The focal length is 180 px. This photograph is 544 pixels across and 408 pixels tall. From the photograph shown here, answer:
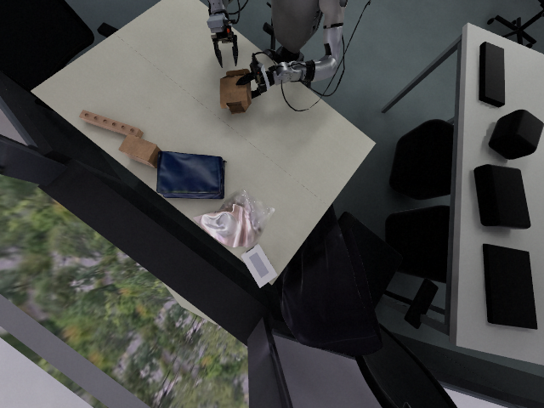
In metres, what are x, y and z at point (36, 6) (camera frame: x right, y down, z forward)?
(-1.306, -1.098, 1.019)

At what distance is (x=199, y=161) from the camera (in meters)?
0.67

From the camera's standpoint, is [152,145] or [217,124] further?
[217,124]

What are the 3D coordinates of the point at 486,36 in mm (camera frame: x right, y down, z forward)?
(1320, -1028, 1128)

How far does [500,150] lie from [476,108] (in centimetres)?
26.5

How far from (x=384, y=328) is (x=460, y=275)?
0.47 m

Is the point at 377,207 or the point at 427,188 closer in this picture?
the point at 427,188

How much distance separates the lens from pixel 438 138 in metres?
1.37

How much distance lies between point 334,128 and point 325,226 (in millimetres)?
474

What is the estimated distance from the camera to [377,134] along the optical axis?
5.908 feet

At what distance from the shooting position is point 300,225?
733 millimetres

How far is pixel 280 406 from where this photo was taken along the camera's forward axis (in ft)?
1.54

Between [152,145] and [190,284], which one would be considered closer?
[152,145]

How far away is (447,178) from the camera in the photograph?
132.6 centimetres

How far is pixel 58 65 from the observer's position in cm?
117.0

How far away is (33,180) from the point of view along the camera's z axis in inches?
34.73

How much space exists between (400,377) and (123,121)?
4.546 feet
